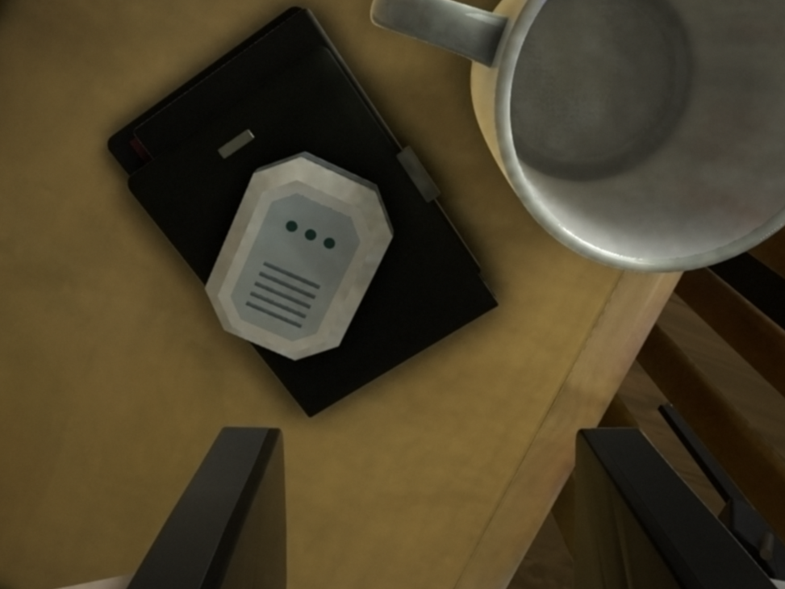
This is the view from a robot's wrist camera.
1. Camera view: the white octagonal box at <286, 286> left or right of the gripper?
Relative to the gripper, the white octagonal box is on the left.
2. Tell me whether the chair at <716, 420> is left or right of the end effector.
In the photo, the chair at <716, 420> is found to the right of the gripper.
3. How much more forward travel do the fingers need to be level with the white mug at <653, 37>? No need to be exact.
To be level with the white mug at <653, 37>, the gripper must still advance 6in.
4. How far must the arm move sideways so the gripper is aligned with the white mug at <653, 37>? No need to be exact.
The lateral move that lines the hand up with the white mug at <653, 37> is 3in to the right.
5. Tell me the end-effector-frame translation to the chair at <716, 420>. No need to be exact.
Measured from the fingertips in the tool frame, the chair at <716, 420> lies 6in to the right, 3in down and 10in forward.
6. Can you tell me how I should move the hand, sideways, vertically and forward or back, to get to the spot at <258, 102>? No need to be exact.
The move that takes the tool tip to the spot at <258, 102>, in its own frame, is 2in to the left, 2in up and 5in forward.
